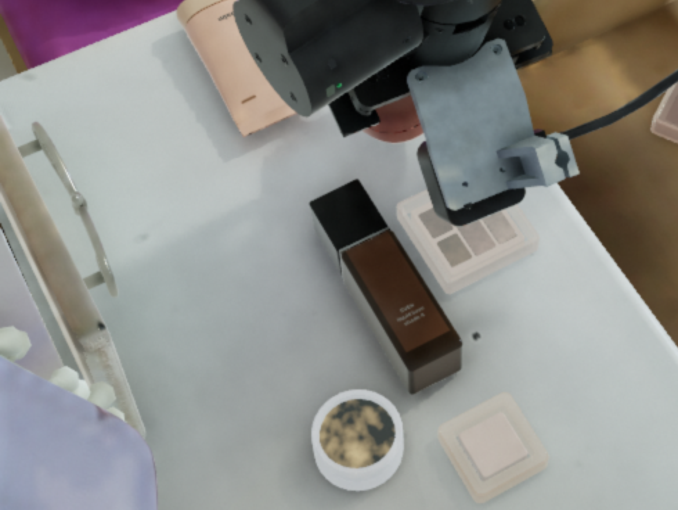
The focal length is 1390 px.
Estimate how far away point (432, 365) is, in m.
0.70
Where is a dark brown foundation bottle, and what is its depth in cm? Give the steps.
Location: (406, 334)
Edge pixels: (360, 239), (442, 379)
Apparent size = √((442 − 360)² + (379 − 239)²) = 162 px
Real size ≈ 8.4 cm
Depth = focal length × real size ÷ apparent size = 1390 × 8.4 ÷ 162 = 72.1 cm
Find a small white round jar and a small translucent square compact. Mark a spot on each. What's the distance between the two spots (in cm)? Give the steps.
Small white round jar: pixel (360, 482), depth ≈ 67.7 cm
Small translucent square compact: pixel (496, 441), depth ≈ 69.1 cm
Difference across the image ≈ 6.9 cm
Depth difference = 69.1 − 67.7 = 1.4 cm
Total distance = √(difference across the image² + depth difference²) = √(6.9² + 1.4²) = 7.0 cm
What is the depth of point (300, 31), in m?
0.55
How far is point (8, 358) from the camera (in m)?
0.52
